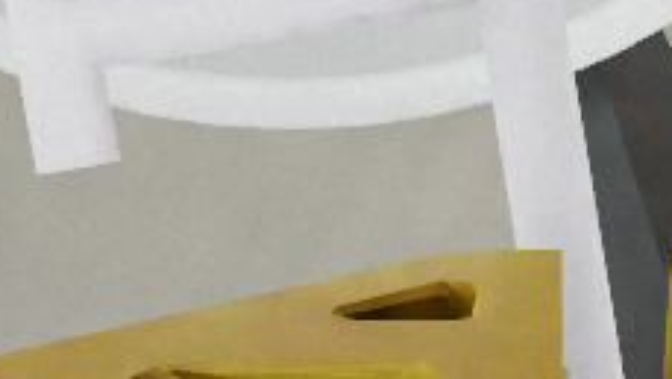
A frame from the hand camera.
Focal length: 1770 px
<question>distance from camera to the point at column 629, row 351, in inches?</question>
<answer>16.7in</answer>
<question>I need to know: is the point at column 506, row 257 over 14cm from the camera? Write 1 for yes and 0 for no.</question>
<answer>0</answer>
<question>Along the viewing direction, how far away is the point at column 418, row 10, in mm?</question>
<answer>91mm</answer>
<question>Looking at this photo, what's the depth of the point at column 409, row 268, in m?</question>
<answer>0.077m</answer>
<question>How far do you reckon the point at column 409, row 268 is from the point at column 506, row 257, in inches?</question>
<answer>0.2in</answer>
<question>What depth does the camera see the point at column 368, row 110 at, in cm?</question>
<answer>55.2cm</answer>
